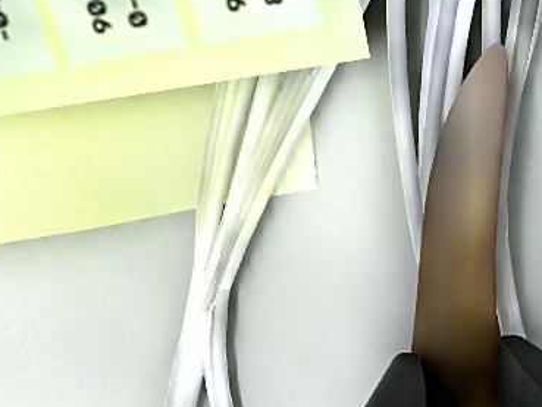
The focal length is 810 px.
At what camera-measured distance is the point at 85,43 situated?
104 millimetres

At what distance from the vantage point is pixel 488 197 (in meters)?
0.101

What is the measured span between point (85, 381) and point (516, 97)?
0.256ft

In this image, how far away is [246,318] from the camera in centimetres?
12.2

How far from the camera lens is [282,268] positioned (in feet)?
0.387

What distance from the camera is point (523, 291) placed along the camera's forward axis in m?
0.113

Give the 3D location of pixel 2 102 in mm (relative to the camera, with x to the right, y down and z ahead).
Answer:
(-33, -13, 108)

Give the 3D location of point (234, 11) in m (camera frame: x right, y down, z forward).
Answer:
(-0.004, -0.023, 0.100)

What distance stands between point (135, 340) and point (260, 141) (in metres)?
0.039

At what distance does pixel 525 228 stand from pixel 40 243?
7.0cm

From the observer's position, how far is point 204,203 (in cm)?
11.3

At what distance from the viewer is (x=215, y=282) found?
117mm

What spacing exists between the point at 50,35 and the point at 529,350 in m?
0.071

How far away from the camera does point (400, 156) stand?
4.20 inches

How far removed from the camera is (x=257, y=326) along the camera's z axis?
122 mm

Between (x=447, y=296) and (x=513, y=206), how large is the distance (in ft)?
0.052

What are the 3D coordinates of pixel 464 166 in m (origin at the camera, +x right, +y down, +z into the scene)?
(0.024, -0.005, 0.100)
